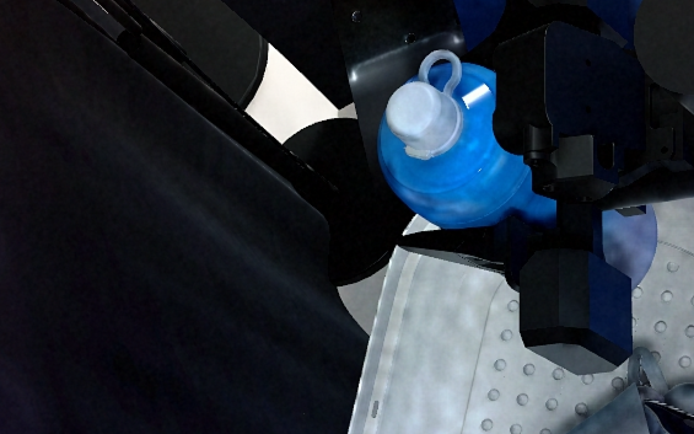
**Compute the depth of the spot at 429,150 in camera coordinates.
1) 51 centimetres
2) 96 centimetres
3) 334 centimetres
4) 179 centimetres**
2

**How far does the camera sit from the spot at 660,391?
1) 75 centimetres
2) 113 centimetres**
2

**Find the real distance, not the image one, between the spot at 429,150 and the spot at 423,119. Round it.**
2 centimetres.

**State how much farther from the camera the spot at 654,417 is than the spot at 423,119.
1) 16 centimetres
2) 23 centimetres
3) 47 centimetres
4) 33 centimetres**
1

**What is the distance between the camera and the spot at 629,12?
1) 123 centimetres
2) 13 centimetres
3) 58 centimetres
4) 28 centimetres**
1

**The spot at 674,193: more than 210 centimetres from the lens or not?
1) No
2) Yes**
1

**From where this photo was taken, how far away is the spot at 645,167?
1) 188 centimetres
2) 46 centimetres
3) 379 centimetres
4) 93 centimetres**
4

**The spot at 674,193 to the spot at 654,417, how far?
1) 10 centimetres
2) 19 centimetres
3) 5 centimetres**
2

